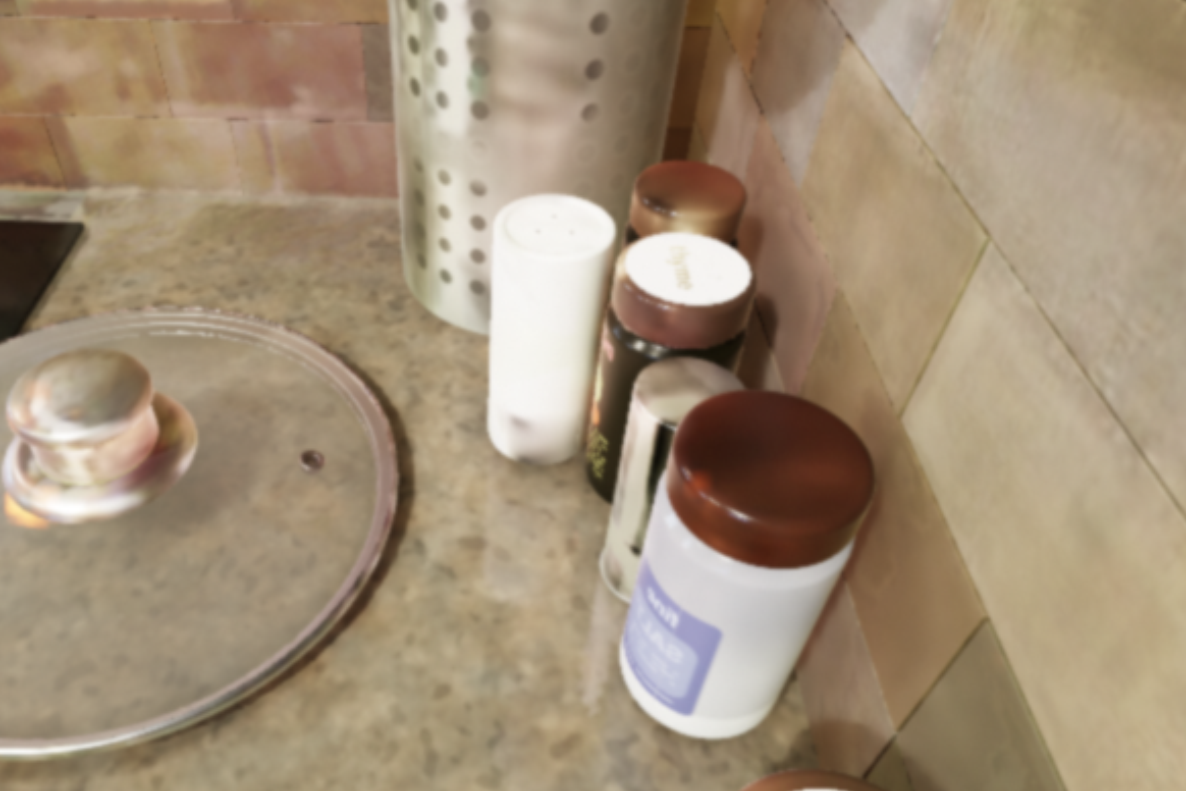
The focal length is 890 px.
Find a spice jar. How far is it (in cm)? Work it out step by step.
Position in the image: (545, 396)
Opposite edges: (545, 464), (555, 194)
Size in the image = sqrt((555 - 545)^2 + (464 - 194)^2) = 270 px
Physical size ≈ 9.5 cm
Distance = focal length * physical size / size in the image = 890 * 9.5 / 270 = 31.3 cm
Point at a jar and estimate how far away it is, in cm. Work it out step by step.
Position in the image: (685, 661)
Opposite edges: (633, 587), (802, 647)
Size in the image = sqrt((802 - 633)^2 + (647 - 587)^2) = 179 px
Physical size ≈ 4.4 cm
Distance = focal length * physical size / size in the image = 890 * 4.4 / 179 = 21.9 cm
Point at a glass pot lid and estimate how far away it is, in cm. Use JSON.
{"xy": [78, 476], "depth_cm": 27.2}
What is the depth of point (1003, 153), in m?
0.165
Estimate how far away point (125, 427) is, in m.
0.265
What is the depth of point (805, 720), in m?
0.254
